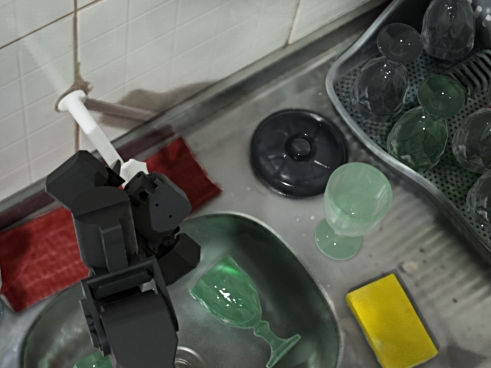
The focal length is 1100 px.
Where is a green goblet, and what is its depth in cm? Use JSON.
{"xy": [421, 152], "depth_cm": 153.4}
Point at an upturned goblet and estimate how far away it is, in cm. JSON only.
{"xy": [390, 88], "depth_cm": 156.1}
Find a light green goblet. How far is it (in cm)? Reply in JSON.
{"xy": [365, 194], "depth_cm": 145.2}
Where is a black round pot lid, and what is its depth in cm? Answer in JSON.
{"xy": [311, 153], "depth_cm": 157.5}
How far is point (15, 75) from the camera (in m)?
1.216
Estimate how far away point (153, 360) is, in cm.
101.3
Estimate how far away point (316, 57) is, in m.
1.651
